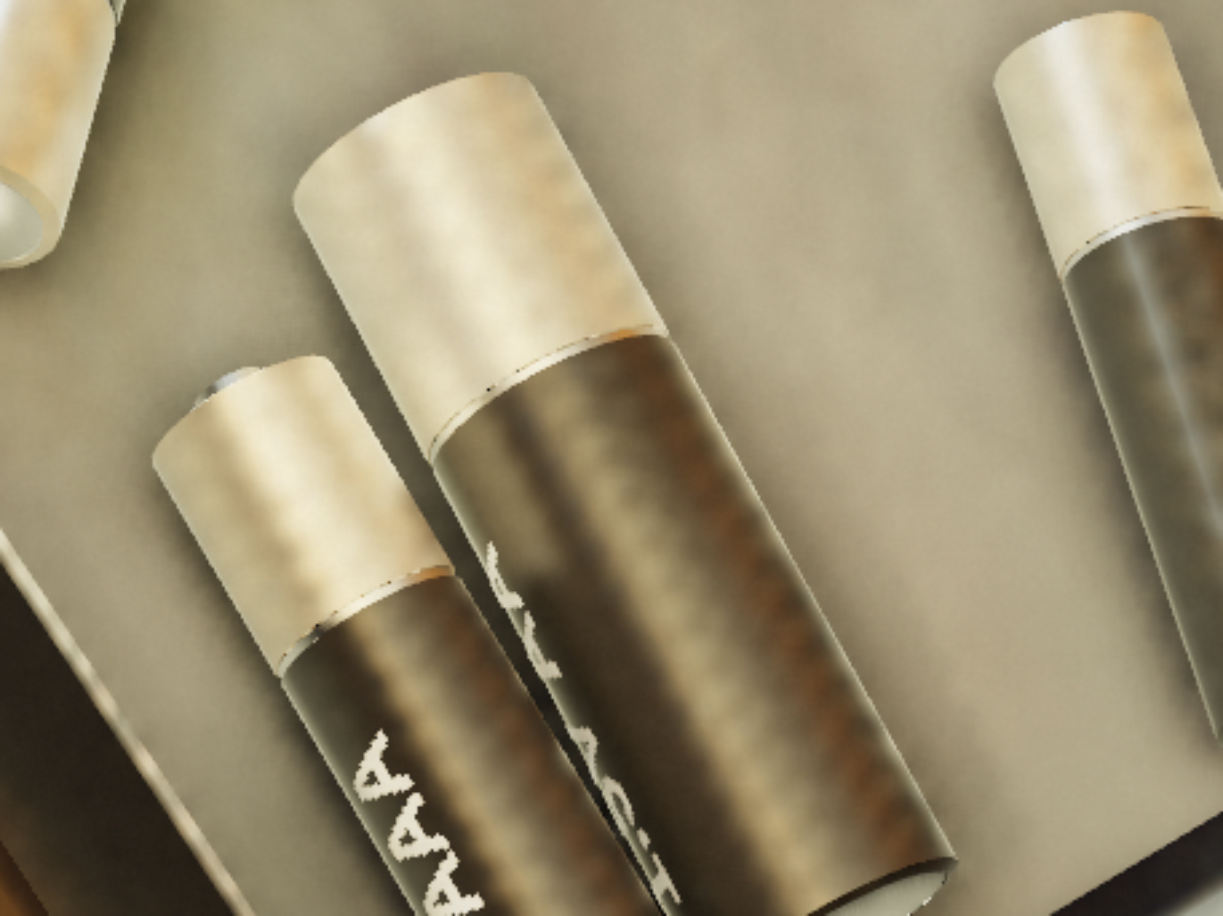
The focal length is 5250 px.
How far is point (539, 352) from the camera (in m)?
0.27
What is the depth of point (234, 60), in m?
0.28
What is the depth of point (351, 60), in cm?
28.6
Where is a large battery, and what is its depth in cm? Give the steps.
Location: (456, 247)
Opposite edges: (497, 597), (740, 464)
Size in the image = √((740 − 497)² + (597 − 464)²) = 277 px
Real size ≈ 1.4 cm
Depth = focal length × real size ÷ size in the image = 5250 × 1.4 ÷ 277 = 26.5 cm
